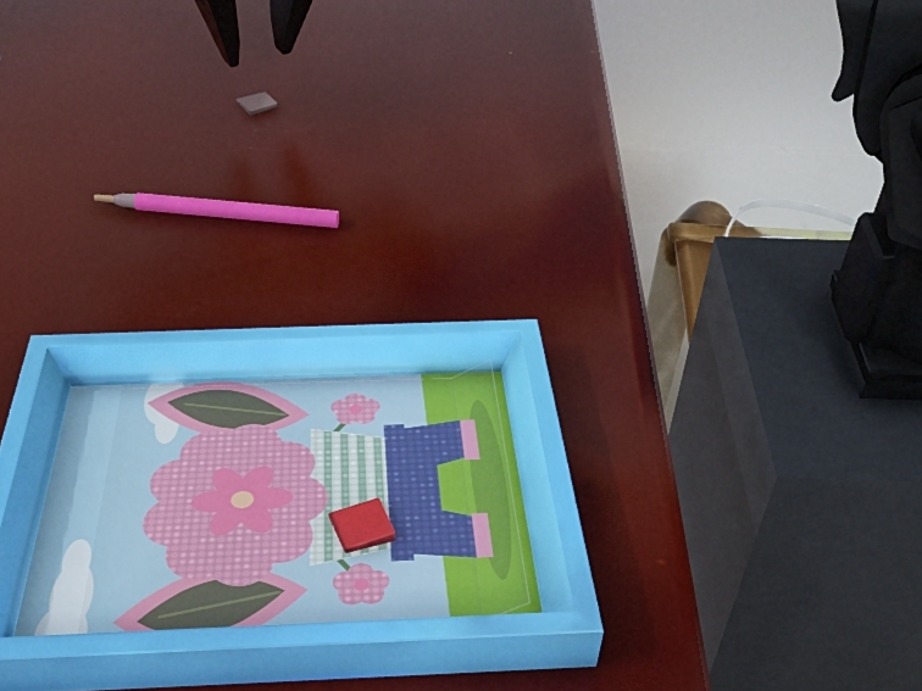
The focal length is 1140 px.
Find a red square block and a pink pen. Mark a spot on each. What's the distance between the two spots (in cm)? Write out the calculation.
Red square block: at (360, 534), depth ≈ 36.2 cm
Pink pen: at (317, 219), depth ≈ 48.7 cm
Gap across the image ≈ 12.1 cm
Depth gap = 48.7 − 36.2 = 12.5 cm
Distance = √(gap across the image² + depth gap²) = √(12.1² + 12.5²) = 17.4 cm
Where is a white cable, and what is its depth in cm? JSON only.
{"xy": [816, 211], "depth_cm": 110.1}
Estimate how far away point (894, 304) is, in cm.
40.4
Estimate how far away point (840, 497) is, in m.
0.398
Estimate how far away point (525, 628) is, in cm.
32.2
